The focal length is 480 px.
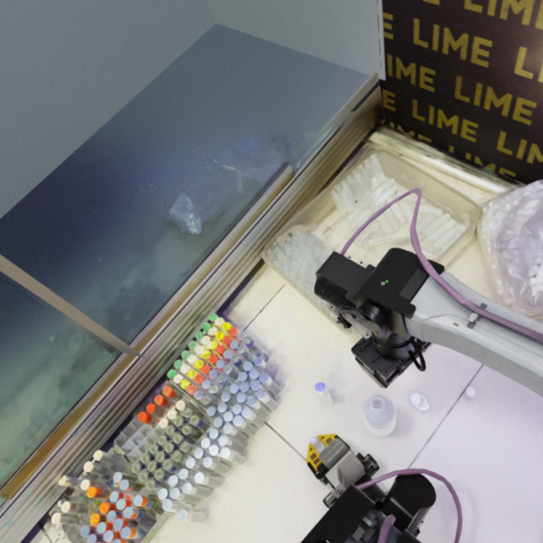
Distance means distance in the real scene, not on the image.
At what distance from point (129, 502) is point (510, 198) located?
849mm

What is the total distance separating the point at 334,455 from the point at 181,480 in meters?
0.272

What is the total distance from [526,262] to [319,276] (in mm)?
423

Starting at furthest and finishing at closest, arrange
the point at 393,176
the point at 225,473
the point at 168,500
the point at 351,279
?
the point at 393,176 > the point at 225,473 > the point at 168,500 > the point at 351,279

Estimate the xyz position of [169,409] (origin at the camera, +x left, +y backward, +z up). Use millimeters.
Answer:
(188, -887, -254)

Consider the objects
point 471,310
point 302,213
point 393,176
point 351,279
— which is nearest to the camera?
point 471,310

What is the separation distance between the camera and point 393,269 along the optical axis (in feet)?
1.581

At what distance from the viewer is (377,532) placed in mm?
480

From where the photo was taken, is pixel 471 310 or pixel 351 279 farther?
pixel 351 279

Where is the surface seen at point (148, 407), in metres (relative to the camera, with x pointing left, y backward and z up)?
(0.218, -0.853, -0.241)

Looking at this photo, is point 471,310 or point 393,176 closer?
point 471,310

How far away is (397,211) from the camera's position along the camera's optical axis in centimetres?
100.3

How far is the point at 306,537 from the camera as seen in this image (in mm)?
436

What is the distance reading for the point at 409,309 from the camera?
450mm

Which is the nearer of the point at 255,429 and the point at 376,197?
the point at 255,429

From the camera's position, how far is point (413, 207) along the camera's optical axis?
1.003 meters

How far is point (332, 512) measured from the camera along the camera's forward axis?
1.509 feet

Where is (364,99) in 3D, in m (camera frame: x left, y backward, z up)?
(-0.199, -1.007, 0.366)

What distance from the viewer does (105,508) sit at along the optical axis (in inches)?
30.85

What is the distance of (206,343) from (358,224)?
0.406m

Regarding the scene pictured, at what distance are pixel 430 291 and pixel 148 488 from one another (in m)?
0.586

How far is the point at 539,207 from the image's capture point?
80.1 cm

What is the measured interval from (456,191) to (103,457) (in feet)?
2.660
